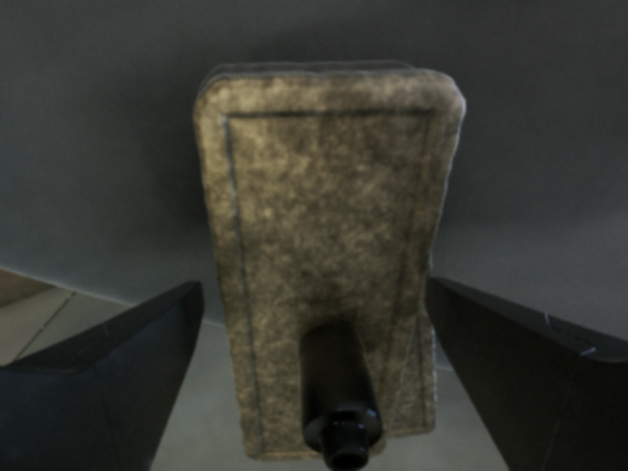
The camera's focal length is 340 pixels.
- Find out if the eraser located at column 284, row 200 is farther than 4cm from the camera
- Yes
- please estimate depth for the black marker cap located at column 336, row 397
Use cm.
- 7.1cm
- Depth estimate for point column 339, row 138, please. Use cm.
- 6.6cm
